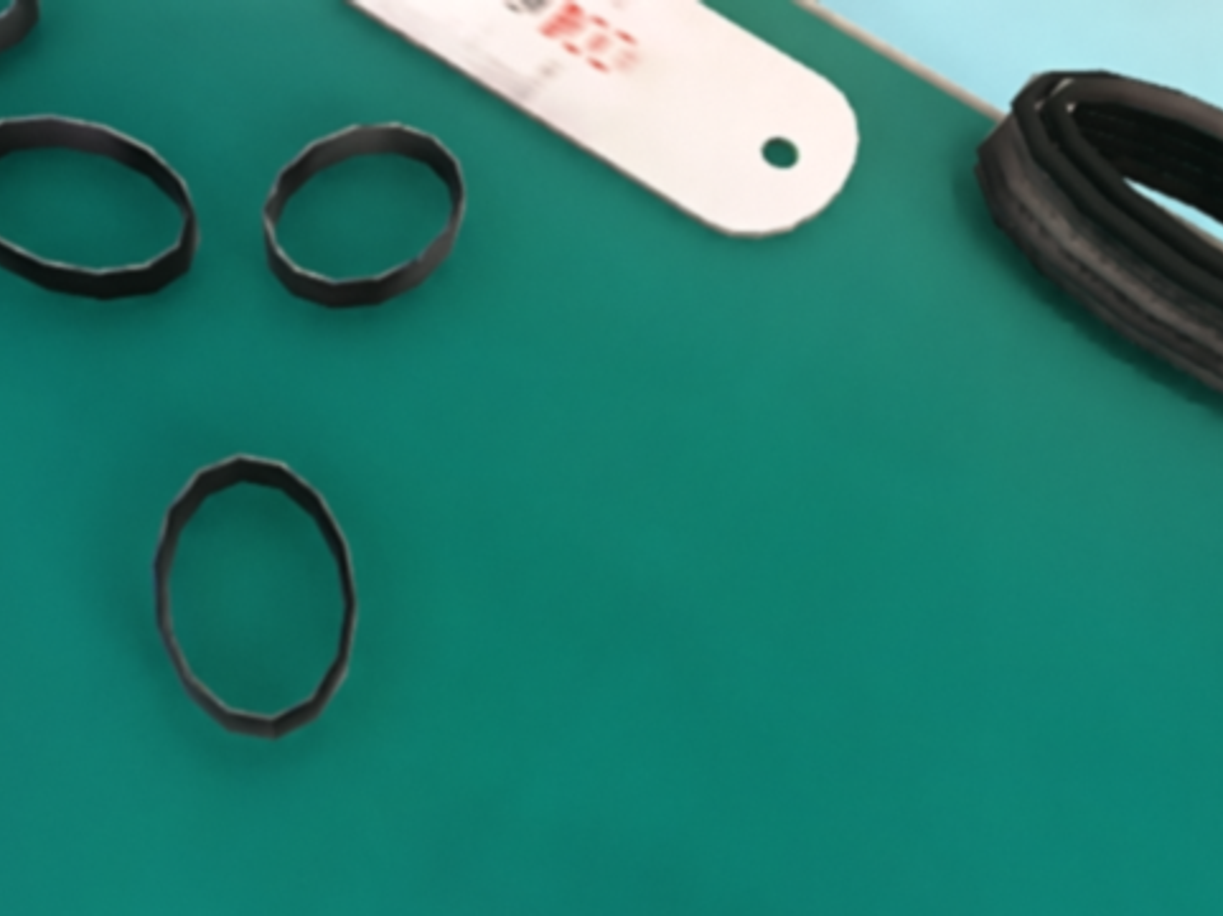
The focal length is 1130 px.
the small black ring at 403,136 breadth ... 25 millimeters
estimated depth of the black coil at 1071,151 ... 148 millimeters
camera range to the ruler at 675,108 ... 160 millimeters
